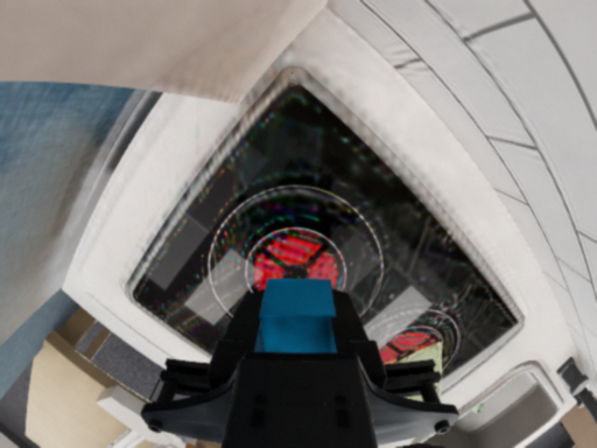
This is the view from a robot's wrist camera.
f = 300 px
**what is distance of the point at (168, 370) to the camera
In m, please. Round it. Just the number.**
0.10

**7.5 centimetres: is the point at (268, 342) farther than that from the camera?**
yes

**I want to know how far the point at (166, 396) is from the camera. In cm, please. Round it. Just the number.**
8

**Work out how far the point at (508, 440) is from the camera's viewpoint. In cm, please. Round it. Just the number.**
31

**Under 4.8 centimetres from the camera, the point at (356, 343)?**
no

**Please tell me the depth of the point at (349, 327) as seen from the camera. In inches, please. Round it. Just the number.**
4

